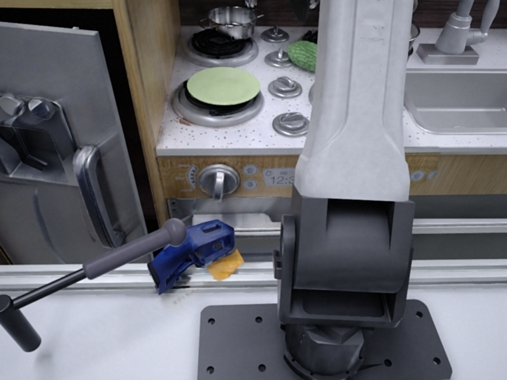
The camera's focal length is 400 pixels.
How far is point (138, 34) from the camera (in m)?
0.408
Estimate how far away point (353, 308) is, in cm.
27.3
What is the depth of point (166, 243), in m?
0.306
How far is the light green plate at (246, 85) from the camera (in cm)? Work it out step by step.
Actual span ≈ 10.0 cm
Edge pixels: (187, 85), (260, 85)
Span in the image = 260 - 187 = 73 px
Distance = focal length * actual span / span in the image = 400 * 10.0 / 73 = 54.8 cm
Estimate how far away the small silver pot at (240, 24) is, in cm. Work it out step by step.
Actual span ≈ 8.9 cm
Edge pixels: (201, 20), (254, 26)
Span in the image = sqrt((254 - 201)^2 + (26 - 20)^2) = 53 px
Distance = focal length * actual span / span in the image = 400 * 8.9 / 53 = 67.2 cm
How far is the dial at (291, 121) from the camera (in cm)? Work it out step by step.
Actual span ≈ 3.4 cm
Edge pixels: (278, 121), (304, 121)
Span in the image = 304 - 278 = 26 px
Distance = focal length * actual span / span in the image = 400 * 3.4 / 26 = 52.3 cm
